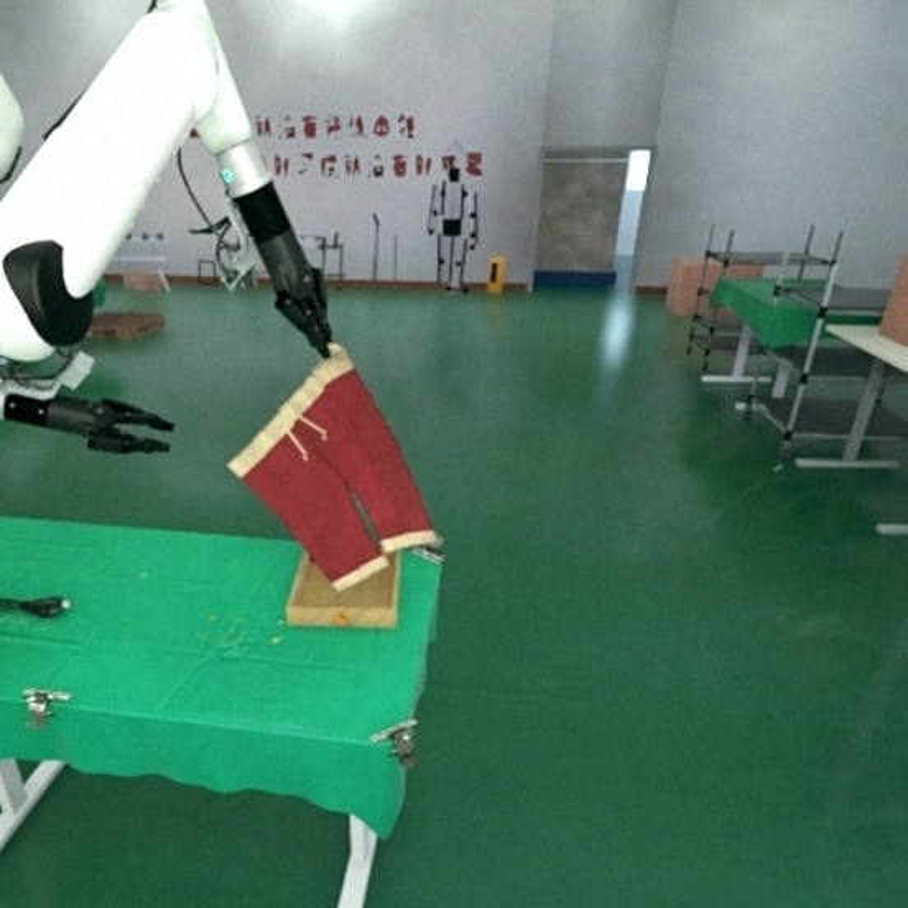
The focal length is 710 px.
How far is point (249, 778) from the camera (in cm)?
116.2
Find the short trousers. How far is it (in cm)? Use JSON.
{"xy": [319, 510], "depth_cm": 125.2}
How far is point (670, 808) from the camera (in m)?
1.793
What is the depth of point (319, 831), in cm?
173.6
